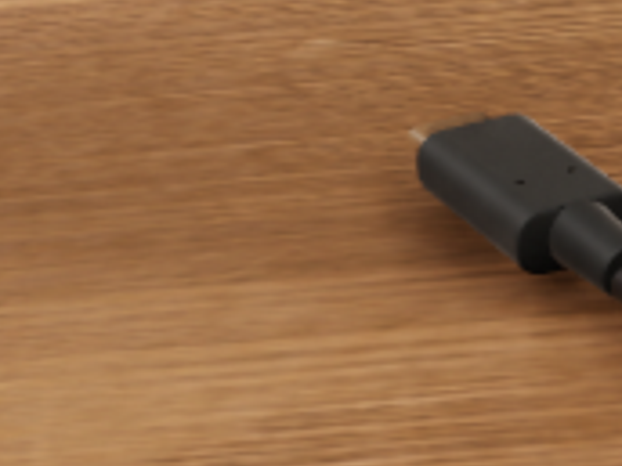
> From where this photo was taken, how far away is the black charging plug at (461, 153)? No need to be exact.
Around 34 centimeters
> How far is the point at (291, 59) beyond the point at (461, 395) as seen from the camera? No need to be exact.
Around 8 centimeters
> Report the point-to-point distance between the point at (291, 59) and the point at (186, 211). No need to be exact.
Around 4 centimeters
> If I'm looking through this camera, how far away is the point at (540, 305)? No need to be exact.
Around 32 centimeters
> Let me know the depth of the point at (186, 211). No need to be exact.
Around 35 centimeters
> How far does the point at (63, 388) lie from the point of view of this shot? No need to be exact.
Around 32 centimeters
